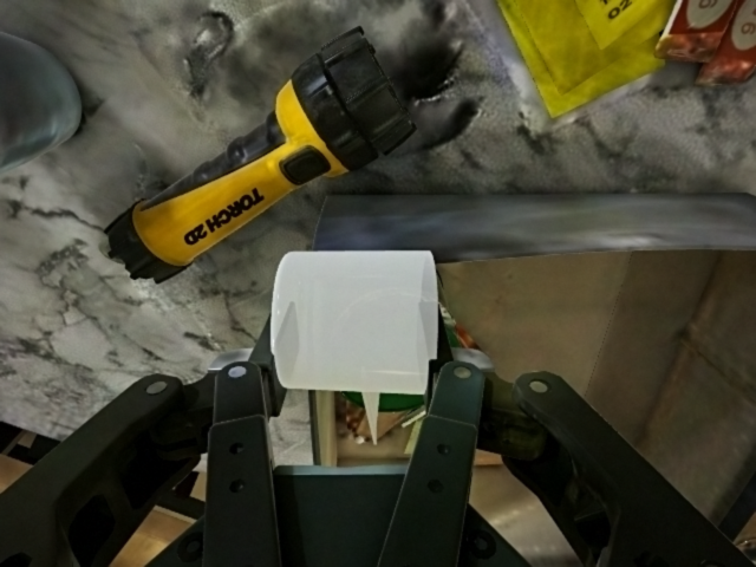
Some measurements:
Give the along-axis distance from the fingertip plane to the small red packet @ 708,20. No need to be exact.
About 16 cm
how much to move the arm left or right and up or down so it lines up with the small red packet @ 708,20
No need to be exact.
20 cm right, 11 cm up
